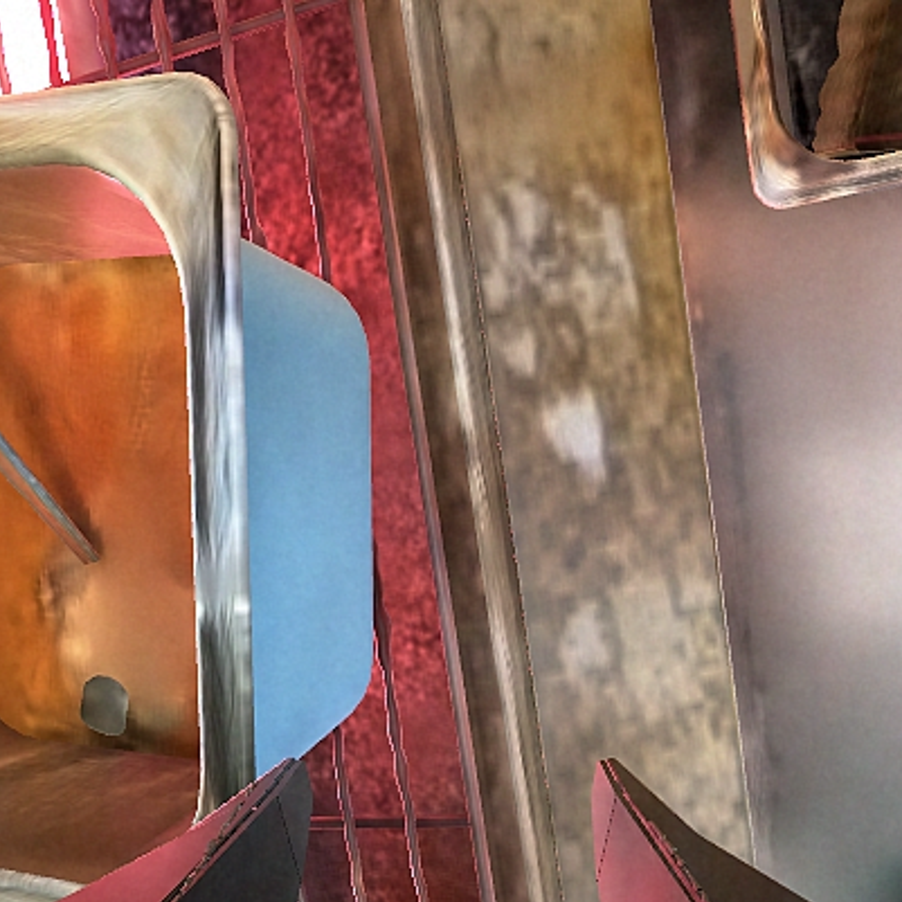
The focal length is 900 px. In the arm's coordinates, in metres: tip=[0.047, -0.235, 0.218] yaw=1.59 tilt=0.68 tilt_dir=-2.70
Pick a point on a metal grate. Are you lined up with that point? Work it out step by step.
Metal grate: pixel (358, 34)
Where the gripper would land, going straight down: (627, 586)
Error right in the image ≈ -0.075 m
Error up in the image ≈ 0.161 m
Image right, in the arm's axes = (cos(yaw), sin(yaw)) = (cos(1.59), sin(1.59)) = (-0.019, 1.000)
Image up, in the arm's axes = (-sin(yaw), cos(yaw)) = (-1.000, -0.019)
Move = error right × image right + error up × image up = -0.075 × (-0.019, 1.000) + 0.161 × (-1.000, -0.019) = (-0.160, -0.078) m
Target = tip + move = (0.047, -0.235) + (-0.160, -0.078) = (-0.113, -0.313) m
Length of the move = √((-0.160)² + (-0.078)²) = 0.178 m
Lined up (within 0.02 m)? 0.178 ≥ 0.02, so no
